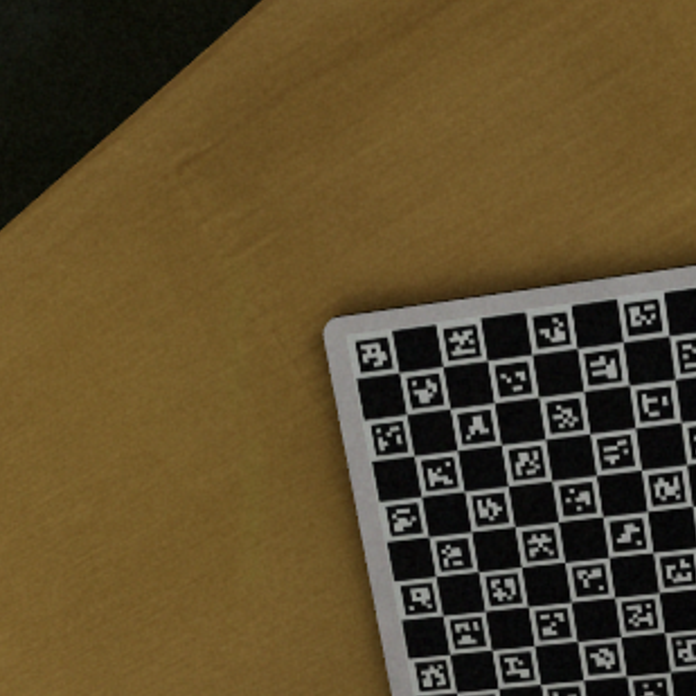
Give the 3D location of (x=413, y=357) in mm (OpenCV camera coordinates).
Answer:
(30, 4, 522)

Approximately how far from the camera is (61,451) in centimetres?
57.4

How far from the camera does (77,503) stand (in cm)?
57.9

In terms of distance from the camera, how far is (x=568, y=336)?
507 millimetres

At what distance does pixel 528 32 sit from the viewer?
0.48m

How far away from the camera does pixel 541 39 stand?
0.48 metres

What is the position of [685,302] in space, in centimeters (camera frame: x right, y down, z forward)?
(14.8, -2.0, 49.3)

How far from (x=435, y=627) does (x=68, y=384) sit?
0.21 metres

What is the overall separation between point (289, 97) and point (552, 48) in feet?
0.39

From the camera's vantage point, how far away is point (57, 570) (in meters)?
0.59

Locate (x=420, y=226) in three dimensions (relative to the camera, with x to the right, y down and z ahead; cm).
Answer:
(3.3, -5.5, 51.4)

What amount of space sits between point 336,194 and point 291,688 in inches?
9.69

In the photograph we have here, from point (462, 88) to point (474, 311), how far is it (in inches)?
3.87

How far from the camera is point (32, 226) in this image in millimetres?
549

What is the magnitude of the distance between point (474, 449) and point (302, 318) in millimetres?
99

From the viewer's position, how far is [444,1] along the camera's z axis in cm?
48.8

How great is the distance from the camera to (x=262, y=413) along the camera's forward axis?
1.804ft
